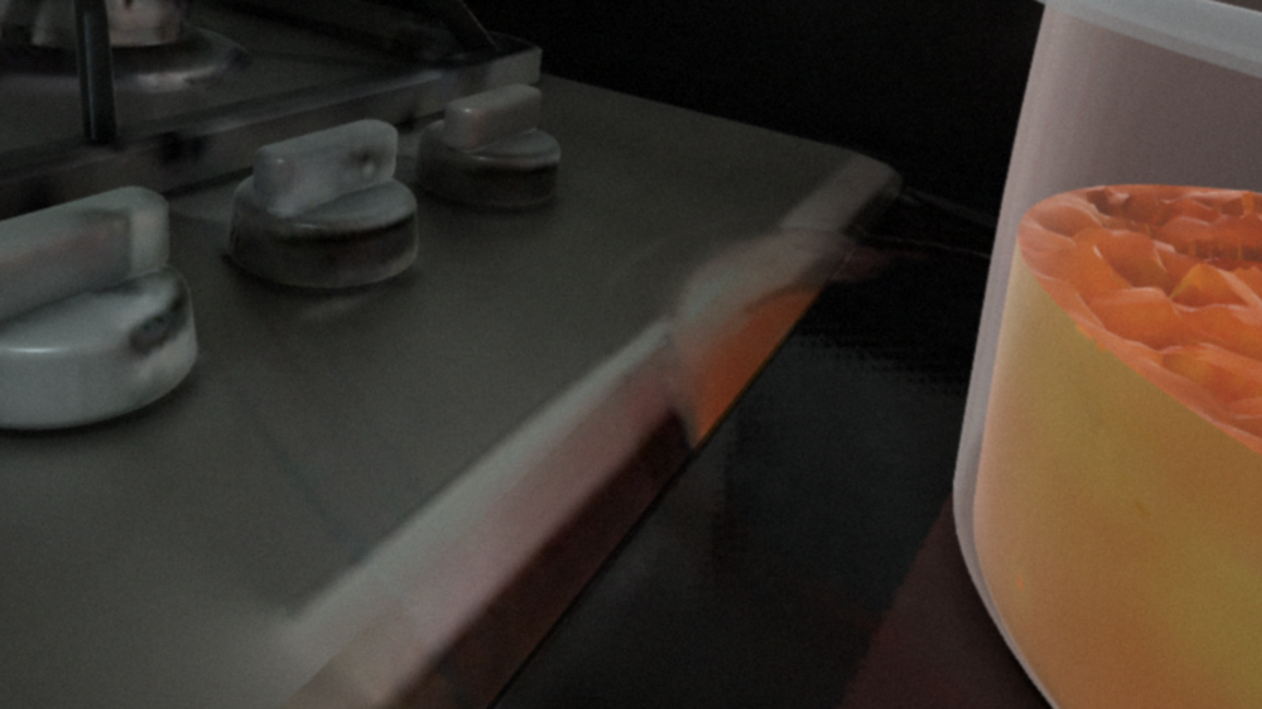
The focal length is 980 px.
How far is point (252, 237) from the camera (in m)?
0.19
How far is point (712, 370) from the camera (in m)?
0.18
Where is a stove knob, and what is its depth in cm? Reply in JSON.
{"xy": [83, 312], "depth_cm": 14.2}
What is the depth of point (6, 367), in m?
0.13
